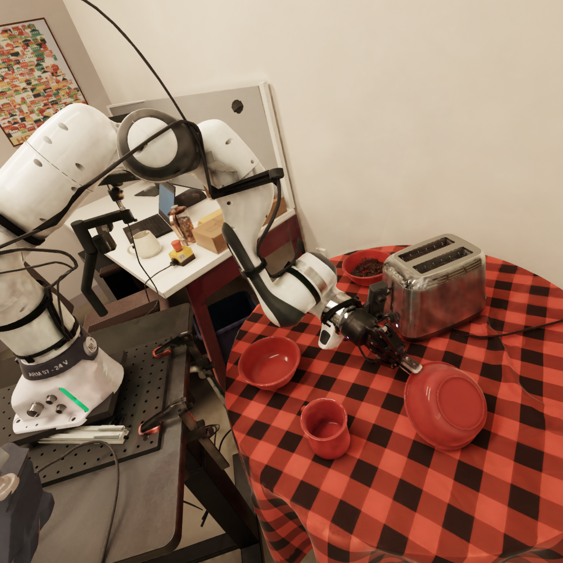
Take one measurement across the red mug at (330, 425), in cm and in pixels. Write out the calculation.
Real size ≈ 8.5 cm
Edges: (307, 437), (347, 418)
Size in pixels = √((347 − 307)² + (437 − 418)²) = 44 px
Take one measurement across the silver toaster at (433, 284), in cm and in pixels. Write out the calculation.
Real size ≈ 23.0 cm
Edges: (417, 243), (451, 330)
Size in pixels = √((451 − 417)² + (330 − 243)²) = 93 px
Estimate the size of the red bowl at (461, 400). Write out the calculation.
Real size ≈ 14.2 cm
Edges: (416, 431), (471, 377)
Size in pixels = √((471 − 416)² + (431 − 377)²) = 77 px
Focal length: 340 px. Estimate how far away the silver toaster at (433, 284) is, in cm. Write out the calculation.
Distance from the camera = focal length × real size / size in pixels = 340 × 23.0 / 93 = 84.1 cm
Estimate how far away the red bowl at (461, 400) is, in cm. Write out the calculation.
Distance from the camera = focal length × real size / size in pixels = 340 × 14.2 / 77 = 62.7 cm
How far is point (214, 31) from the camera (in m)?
1.485
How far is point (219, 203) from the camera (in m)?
0.643
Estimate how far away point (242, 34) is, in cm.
138.4
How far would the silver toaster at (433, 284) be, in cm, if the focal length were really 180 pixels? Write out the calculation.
Distance from the camera = focal length × real size / size in pixels = 180 × 23.0 / 93 = 44.5 cm
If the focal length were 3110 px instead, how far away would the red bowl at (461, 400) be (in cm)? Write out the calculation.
Distance from the camera = focal length × real size / size in pixels = 3110 × 14.2 / 77 = 573.5 cm
